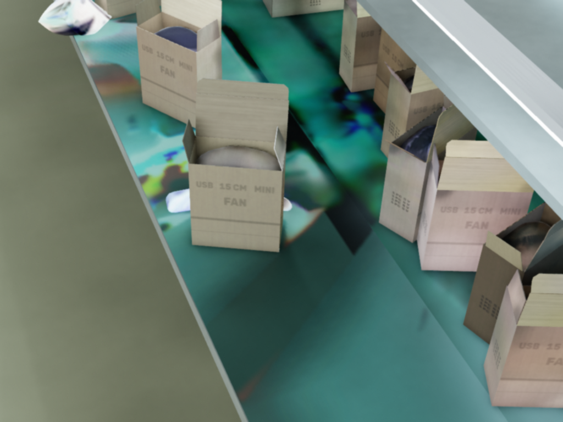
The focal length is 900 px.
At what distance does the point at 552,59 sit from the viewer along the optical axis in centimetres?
154.0

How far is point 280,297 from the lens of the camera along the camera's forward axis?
1874 mm

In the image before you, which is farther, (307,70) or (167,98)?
(307,70)

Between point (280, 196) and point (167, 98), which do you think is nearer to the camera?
point (280, 196)

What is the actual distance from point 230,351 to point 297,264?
0.916 ft

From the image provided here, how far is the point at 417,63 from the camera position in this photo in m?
1.546

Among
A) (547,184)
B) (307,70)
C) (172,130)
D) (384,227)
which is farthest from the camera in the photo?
(307,70)

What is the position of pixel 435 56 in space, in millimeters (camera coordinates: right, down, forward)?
(263, -263, 1533)

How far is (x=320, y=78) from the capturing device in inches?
98.01

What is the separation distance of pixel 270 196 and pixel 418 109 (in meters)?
0.451

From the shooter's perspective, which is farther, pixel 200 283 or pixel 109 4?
pixel 109 4

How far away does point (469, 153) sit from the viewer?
5.650 ft

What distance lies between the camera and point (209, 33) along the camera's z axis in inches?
84.95

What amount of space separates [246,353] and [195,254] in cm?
29.8

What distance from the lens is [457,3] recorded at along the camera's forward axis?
1279mm

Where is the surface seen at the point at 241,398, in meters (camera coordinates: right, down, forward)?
(-0.075, 0.351, 1.681)

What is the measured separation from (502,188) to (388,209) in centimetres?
30.0

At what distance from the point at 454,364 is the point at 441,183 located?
35.6cm

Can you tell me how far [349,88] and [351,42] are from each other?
0.138 m

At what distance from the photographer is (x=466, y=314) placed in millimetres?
1810

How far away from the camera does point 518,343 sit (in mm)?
1564

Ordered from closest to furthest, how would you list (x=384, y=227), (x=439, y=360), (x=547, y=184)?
(x=547, y=184)
(x=439, y=360)
(x=384, y=227)

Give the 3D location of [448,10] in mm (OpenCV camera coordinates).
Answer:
(236, -283, 1263)
